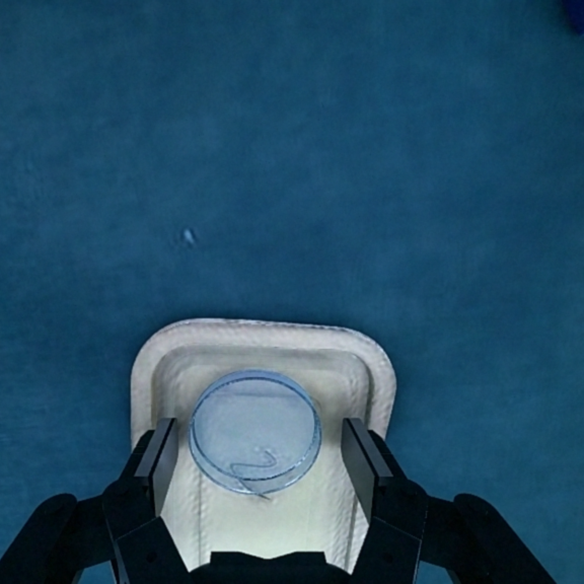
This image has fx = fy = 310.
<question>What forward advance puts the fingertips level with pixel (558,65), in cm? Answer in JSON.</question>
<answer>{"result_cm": 0.6}</answer>
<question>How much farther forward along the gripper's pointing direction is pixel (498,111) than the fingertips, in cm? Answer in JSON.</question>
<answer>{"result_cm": 0.6}</answer>
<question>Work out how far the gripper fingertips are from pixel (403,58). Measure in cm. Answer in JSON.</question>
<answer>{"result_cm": 17.1}</answer>
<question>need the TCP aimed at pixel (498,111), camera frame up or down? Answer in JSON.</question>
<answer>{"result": "up"}</answer>
